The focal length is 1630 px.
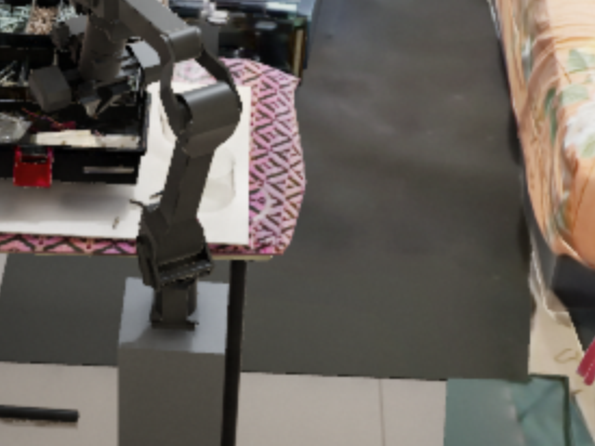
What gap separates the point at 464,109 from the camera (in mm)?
3952

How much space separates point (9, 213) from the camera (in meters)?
2.303

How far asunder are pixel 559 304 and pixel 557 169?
0.272 metres

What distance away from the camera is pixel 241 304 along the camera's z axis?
2.398m

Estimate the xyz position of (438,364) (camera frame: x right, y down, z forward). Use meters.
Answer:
(0.271, 0.275, 3.249)

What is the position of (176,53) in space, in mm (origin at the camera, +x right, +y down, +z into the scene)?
(-142, -200, 1914)

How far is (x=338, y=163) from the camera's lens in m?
3.747

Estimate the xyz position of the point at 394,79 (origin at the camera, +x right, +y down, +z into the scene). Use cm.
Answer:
(23.7, -35.3, 403.6)

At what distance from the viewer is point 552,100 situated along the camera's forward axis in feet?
11.466

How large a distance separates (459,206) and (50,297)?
0.939 meters

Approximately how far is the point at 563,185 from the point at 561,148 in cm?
10.4

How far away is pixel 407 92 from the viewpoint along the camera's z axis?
157.28 inches

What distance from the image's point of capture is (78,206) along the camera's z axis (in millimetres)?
2326

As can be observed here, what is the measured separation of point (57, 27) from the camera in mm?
2174

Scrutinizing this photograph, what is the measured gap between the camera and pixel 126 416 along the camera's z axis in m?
2.211
